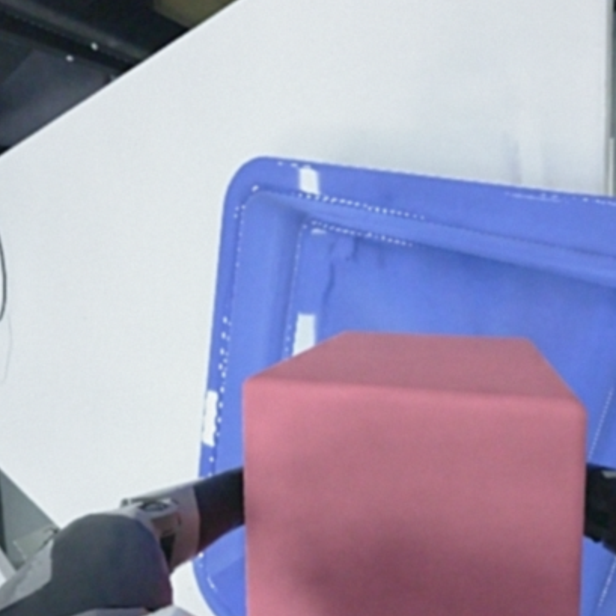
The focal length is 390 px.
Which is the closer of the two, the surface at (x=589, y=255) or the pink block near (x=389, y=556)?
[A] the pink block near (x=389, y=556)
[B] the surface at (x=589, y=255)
A
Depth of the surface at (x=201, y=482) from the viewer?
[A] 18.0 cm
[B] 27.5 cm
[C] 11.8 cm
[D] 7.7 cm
D
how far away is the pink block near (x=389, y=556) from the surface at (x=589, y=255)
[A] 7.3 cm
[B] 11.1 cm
B
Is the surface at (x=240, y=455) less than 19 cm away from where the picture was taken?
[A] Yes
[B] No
B
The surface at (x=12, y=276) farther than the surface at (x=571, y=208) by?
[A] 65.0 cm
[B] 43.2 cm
A
